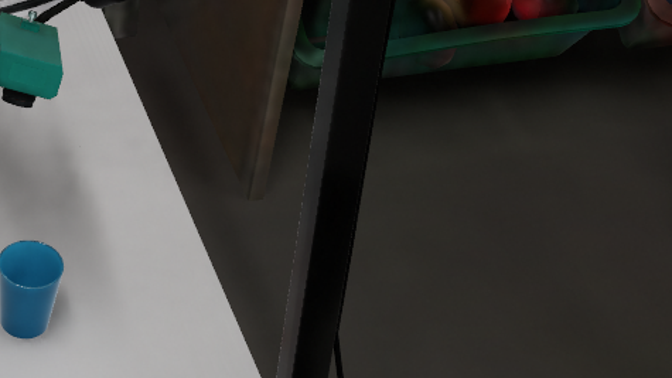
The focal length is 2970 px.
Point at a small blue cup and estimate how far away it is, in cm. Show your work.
Pixel: (19, 273)
Endpoints: (30, 240), (30, 338)
Span in the image = 338 - 240 = 98 px
Physical span ~ 6.2 cm
Depth = focal length * physical span / span in the image = 2970 * 6.2 / 98 = 187.9 cm
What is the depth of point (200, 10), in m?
2.96
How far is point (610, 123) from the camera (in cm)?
300.6
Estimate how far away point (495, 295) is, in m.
2.82
